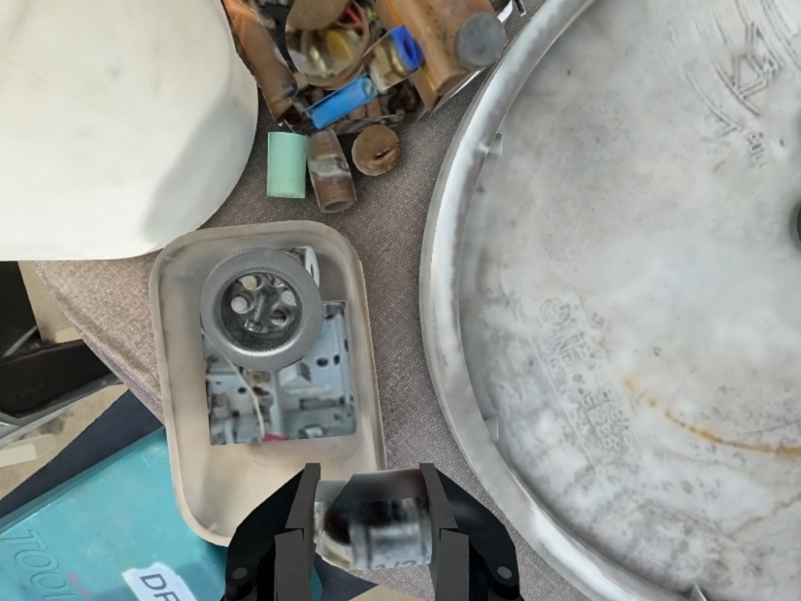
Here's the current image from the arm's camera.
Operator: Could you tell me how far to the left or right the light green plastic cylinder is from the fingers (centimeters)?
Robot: 4.4 to the left
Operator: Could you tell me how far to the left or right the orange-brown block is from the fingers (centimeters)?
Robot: 4.6 to the right
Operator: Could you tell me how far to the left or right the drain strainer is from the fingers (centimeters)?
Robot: 6.3 to the left
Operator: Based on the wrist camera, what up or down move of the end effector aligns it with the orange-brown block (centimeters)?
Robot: 22.1 up
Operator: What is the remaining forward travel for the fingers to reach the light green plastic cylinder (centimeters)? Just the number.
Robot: 3.3
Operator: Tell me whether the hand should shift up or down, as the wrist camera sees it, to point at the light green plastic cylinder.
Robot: up
